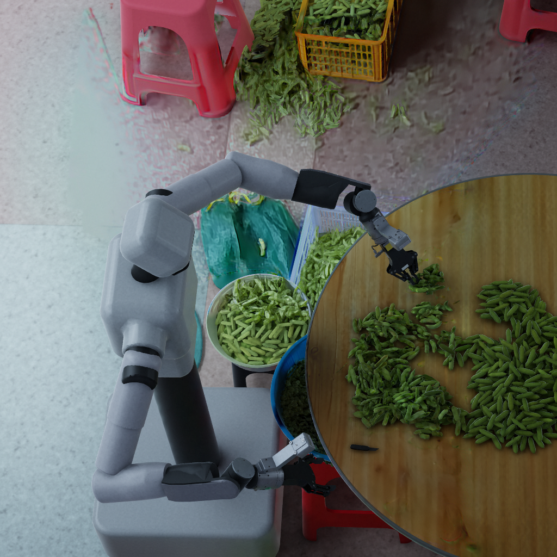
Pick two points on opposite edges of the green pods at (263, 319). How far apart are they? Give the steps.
Physical span ≈ 27.3 cm
Endpoints: (217, 329), (307, 311)
Apparent span = sqrt((307 - 217)^2 + (329 - 311)^2) = 92 px
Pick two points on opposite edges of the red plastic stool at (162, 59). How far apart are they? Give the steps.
Physical span ≈ 40.6 cm
Endpoints: (121, 59), (239, 59)
Apparent span = 239 - 121 = 118 px
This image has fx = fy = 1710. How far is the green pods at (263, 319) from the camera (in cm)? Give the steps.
Distance = focal length * physical span / apparent span = 1710 * 27.3 / 92 = 507.4 cm
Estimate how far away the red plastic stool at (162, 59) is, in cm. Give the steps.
Distance = focal length * physical span / apparent span = 1710 * 40.6 / 118 = 588.4 cm
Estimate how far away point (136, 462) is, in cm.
490.0
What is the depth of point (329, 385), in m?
4.408
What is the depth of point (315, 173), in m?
4.379
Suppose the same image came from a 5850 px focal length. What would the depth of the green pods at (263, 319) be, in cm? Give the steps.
Distance = focal length * physical span / apparent span = 5850 * 27.3 / 92 = 1735.9 cm
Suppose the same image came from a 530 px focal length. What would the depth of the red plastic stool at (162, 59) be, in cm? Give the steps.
Distance = focal length * physical span / apparent span = 530 * 40.6 / 118 = 182.4 cm
